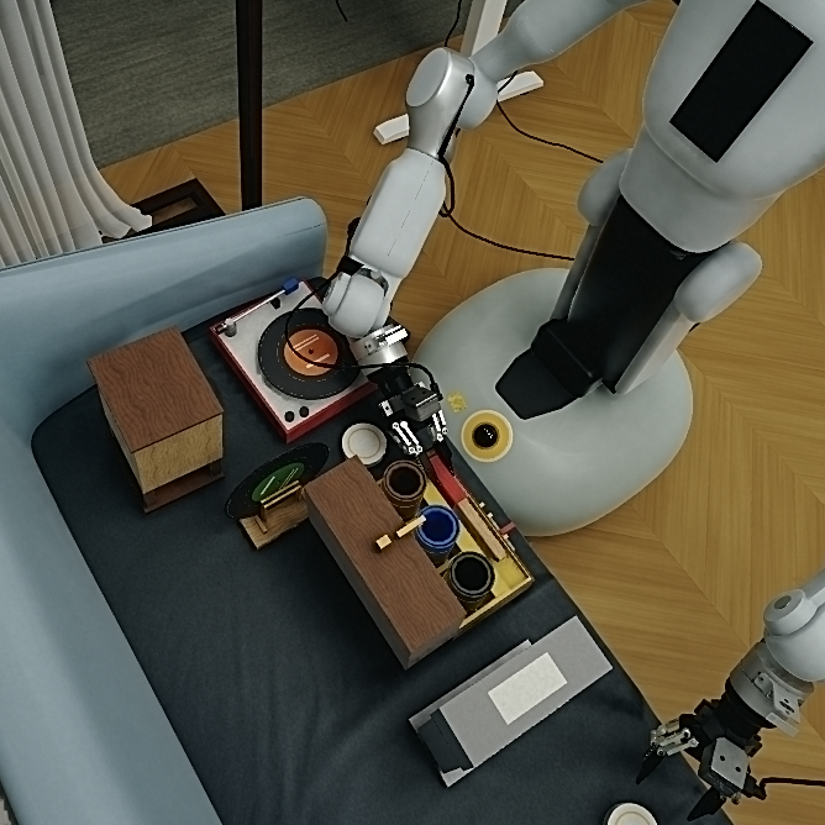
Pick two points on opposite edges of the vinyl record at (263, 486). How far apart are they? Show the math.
Physical span ≈ 17.3 cm
Edge pixels: (223, 511), (328, 448)
Apparent span = √((328 - 223)² + (511 - 448)²) = 122 px
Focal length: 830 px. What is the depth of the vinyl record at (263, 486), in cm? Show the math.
Depth = focal length × physical span / apparent span = 830 × 17.3 / 122 = 117.7 cm
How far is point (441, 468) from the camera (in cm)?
126.8
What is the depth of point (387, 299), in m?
1.259
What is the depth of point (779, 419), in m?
1.919
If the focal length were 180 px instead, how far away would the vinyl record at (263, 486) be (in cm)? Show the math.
Depth = focal length × physical span / apparent span = 180 × 17.3 / 122 = 25.5 cm
